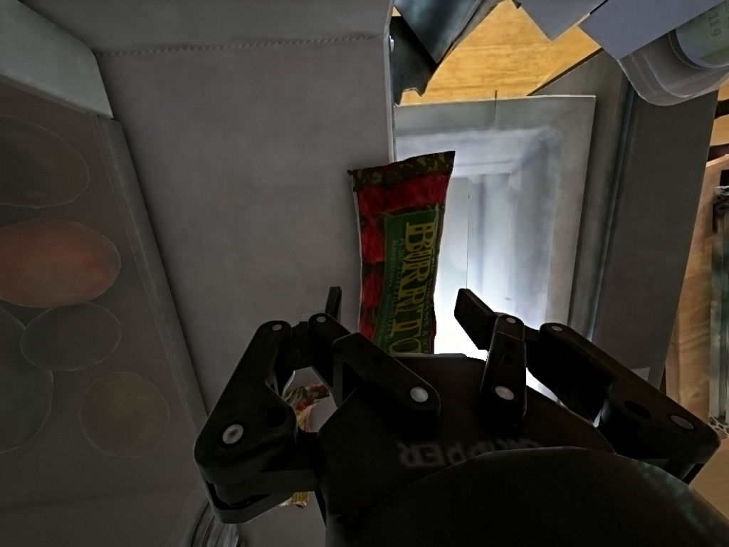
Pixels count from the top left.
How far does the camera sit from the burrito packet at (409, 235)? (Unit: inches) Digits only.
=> 6.4
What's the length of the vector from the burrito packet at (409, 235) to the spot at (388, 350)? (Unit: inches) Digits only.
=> 3.4
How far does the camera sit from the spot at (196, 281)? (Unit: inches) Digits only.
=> 8.3
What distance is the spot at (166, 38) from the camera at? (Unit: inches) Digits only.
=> 6.3
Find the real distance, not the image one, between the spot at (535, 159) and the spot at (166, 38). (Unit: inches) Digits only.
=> 14.8
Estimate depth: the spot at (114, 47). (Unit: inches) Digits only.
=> 6.4
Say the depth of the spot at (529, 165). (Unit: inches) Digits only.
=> 12.4
